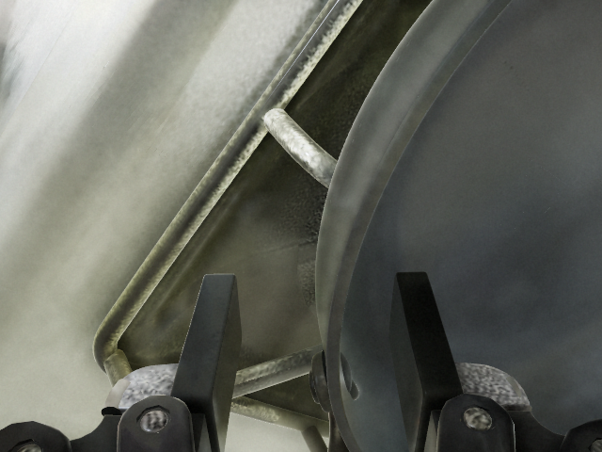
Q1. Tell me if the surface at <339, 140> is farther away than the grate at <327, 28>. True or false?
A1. True

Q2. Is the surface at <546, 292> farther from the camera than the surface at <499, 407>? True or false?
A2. True

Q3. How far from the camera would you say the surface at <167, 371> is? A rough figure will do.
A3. 0.11 m

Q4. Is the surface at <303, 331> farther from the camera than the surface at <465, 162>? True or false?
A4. True

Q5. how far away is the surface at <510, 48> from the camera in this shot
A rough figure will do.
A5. 0.15 m

